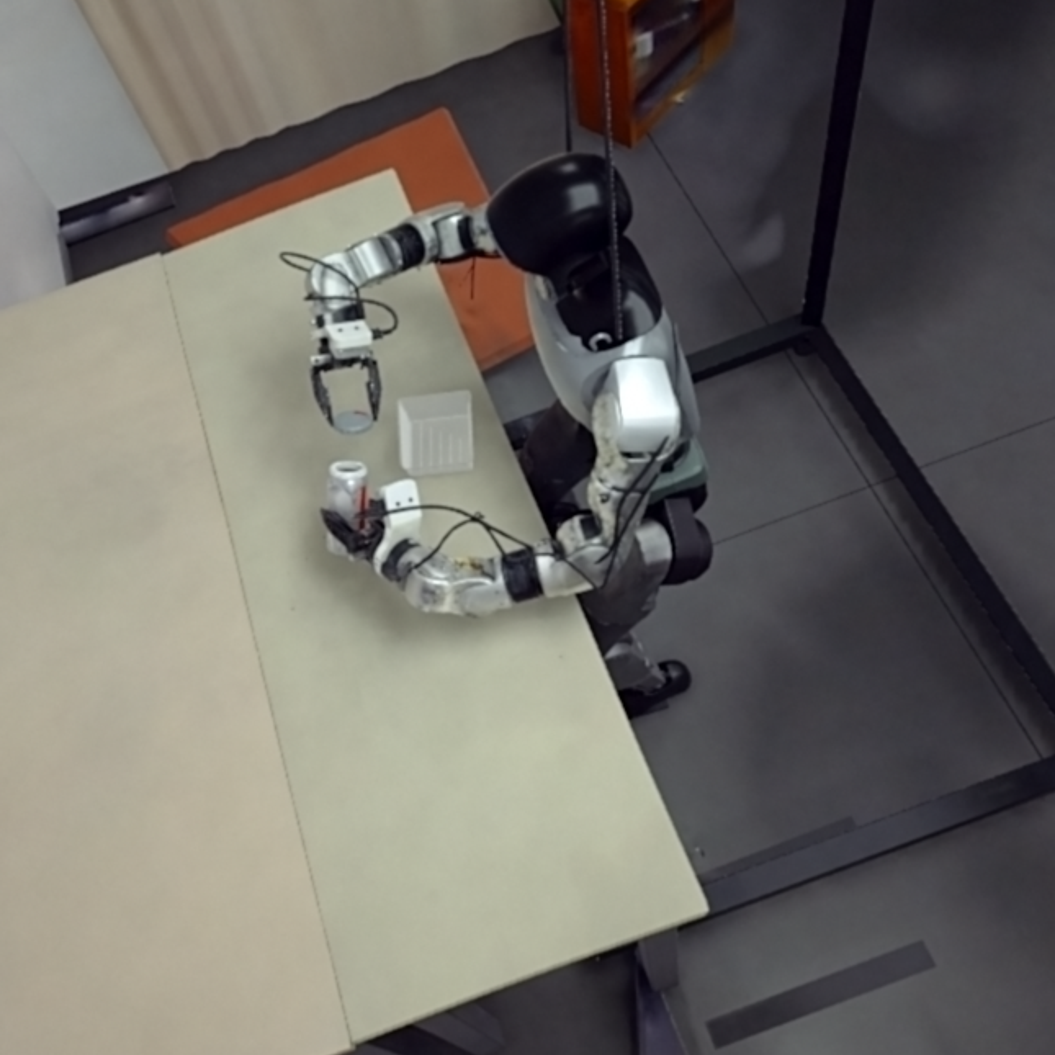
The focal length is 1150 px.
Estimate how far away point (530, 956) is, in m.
1.211
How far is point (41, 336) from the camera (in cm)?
181.3
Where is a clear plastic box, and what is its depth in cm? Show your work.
Position in the image: (427, 432)
Opposite edges: (433, 394), (437, 474)
Size in pixels = sqrt((437 - 433)^2 + (474 - 394)^2) = 80 px
True size: about 10.9 cm
Distance from the camera = focal length * true size / size in pixels = 1150 * 10.9 / 80 = 156.7 cm
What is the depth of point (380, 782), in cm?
133.9
